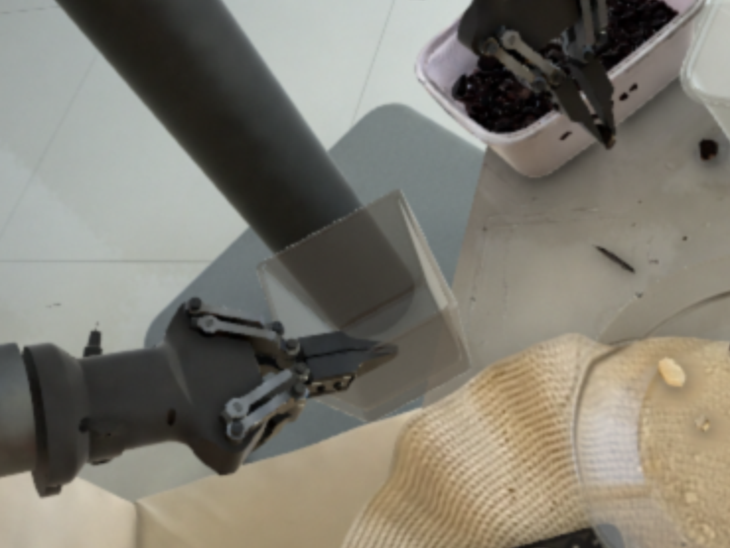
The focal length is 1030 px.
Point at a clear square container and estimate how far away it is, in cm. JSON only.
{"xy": [324, 290], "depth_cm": 67.2}
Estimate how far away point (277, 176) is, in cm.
114.8
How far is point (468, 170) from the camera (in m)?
1.53
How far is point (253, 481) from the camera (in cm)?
110.1
